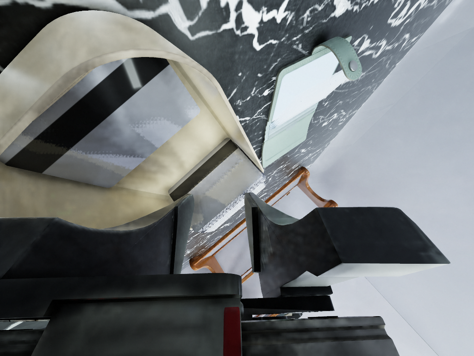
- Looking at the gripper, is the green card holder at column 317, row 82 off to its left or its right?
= right
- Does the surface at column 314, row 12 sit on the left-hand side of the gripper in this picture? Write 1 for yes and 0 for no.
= 0
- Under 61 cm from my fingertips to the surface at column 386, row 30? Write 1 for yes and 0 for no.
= 1
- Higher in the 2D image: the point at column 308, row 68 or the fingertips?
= the point at column 308, row 68
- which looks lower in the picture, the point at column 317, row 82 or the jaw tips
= the jaw tips
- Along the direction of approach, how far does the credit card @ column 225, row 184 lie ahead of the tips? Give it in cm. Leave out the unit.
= 1.4
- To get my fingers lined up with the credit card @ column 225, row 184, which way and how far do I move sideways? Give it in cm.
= 0.3 right
